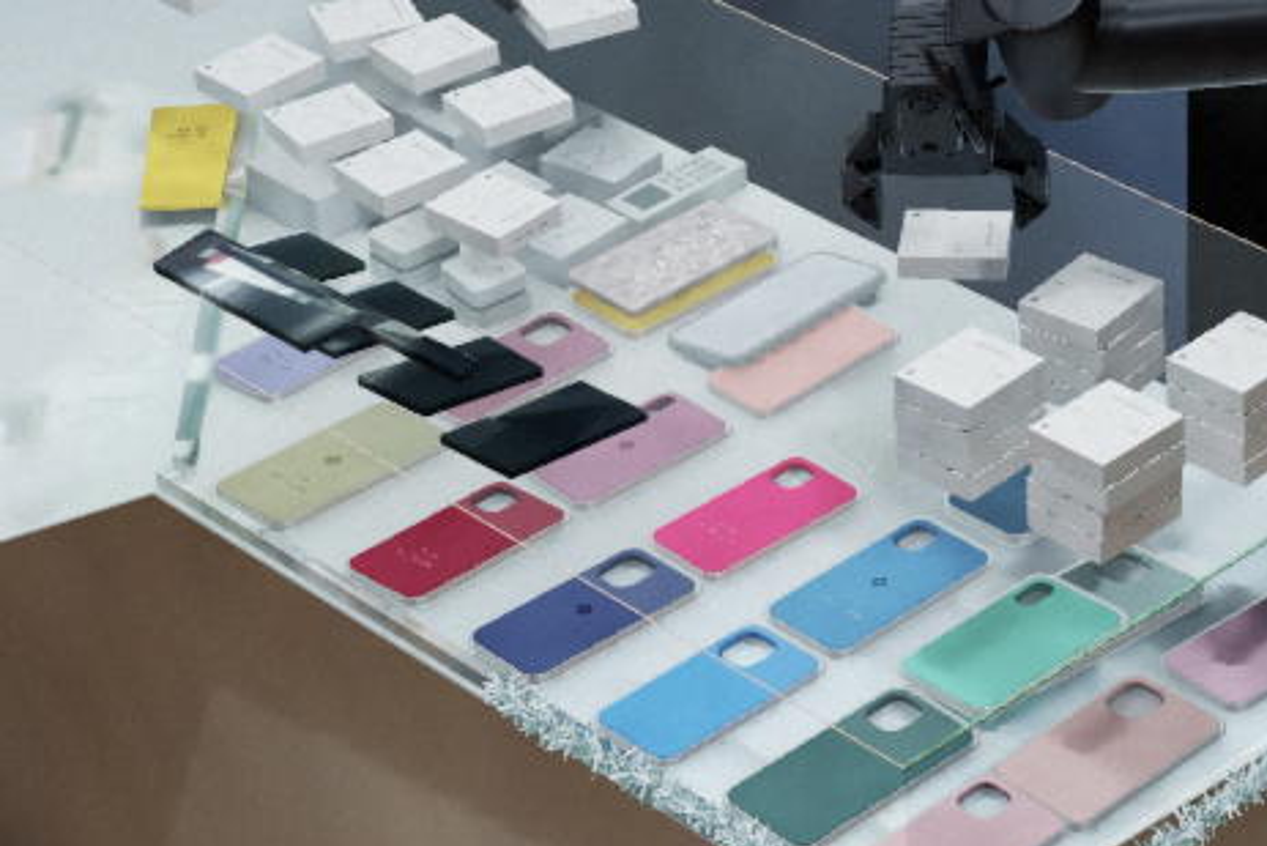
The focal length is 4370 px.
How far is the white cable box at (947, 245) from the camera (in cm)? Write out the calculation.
Real size ≈ 8.2 cm
Endpoints: (900, 245), (1011, 245)
Size in pixels = 1011 - 900 = 111 px
Distance = focal length × real size / size in pixels = 4370 × 8.2 / 111 = 322.8 cm
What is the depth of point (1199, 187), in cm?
366.0
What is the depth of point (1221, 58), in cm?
290.8
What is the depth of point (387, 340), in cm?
309.5
